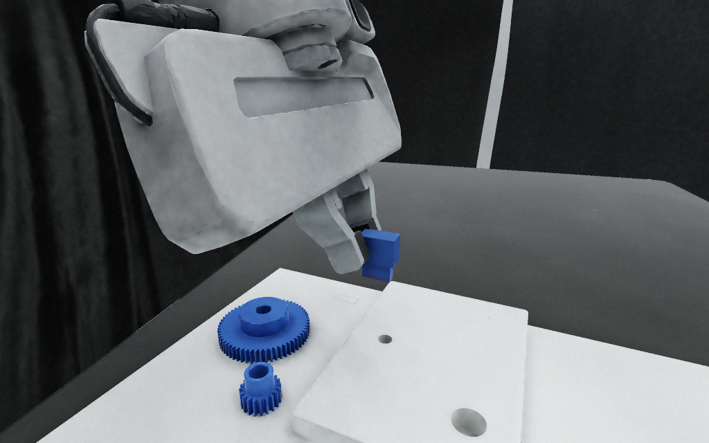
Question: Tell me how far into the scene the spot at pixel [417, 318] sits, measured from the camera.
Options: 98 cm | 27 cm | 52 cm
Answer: 27 cm

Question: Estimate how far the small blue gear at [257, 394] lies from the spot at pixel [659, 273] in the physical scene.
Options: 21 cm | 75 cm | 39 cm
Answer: 39 cm

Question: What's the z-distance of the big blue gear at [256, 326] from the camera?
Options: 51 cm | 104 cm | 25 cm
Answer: 25 cm

